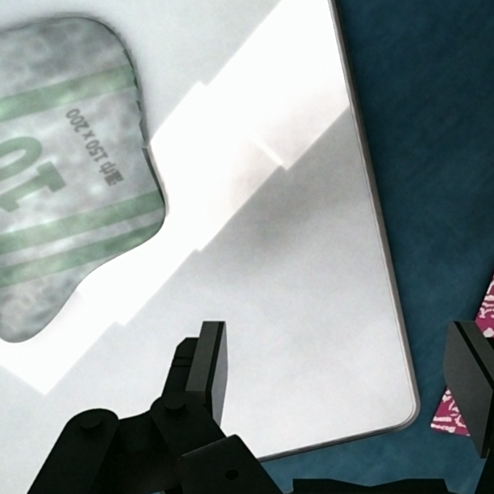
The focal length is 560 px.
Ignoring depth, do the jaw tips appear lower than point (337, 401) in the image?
No.

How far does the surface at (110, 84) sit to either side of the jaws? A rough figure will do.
Left 0.07m.

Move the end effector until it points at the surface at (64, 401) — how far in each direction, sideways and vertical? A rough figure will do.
Left 0.11m / down 0.06m.

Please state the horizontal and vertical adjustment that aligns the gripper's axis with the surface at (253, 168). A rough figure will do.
Left 0.03m / up 0.05m.

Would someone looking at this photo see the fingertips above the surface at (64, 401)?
Yes.

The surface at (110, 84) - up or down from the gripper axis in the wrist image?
Up.

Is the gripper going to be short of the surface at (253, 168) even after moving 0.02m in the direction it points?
Yes.

